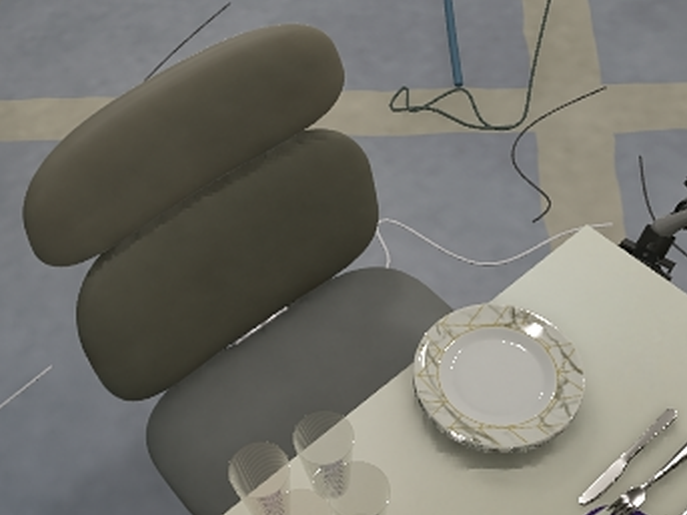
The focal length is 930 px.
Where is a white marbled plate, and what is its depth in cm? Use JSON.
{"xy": [469, 385], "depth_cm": 142.2}
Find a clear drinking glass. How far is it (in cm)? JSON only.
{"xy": [369, 489], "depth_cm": 128.9}
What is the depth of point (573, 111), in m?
2.742
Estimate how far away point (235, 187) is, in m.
1.683
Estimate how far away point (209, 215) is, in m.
1.676
